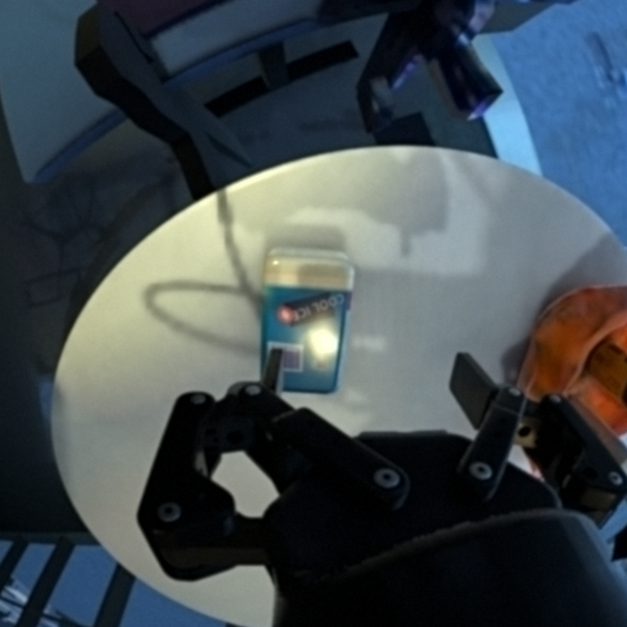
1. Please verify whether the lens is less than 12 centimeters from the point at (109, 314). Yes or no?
no
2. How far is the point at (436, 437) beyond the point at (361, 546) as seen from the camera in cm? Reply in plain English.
The depth gap between the point at (361, 546) and the farther point at (436, 437) is 3.6 centimeters.
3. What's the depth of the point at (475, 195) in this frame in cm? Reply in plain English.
The picture puts the point at (475, 195) at a depth of 23.1 centimeters.
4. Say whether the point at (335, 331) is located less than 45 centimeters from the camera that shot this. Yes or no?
yes
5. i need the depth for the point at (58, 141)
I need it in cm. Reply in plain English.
Along the camera's viewing axis, the point at (58, 141) is 20.8 centimeters out.
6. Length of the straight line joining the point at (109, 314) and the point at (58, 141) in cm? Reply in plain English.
The 3D distance between the point at (109, 314) and the point at (58, 141) comes to 16.4 centimeters.
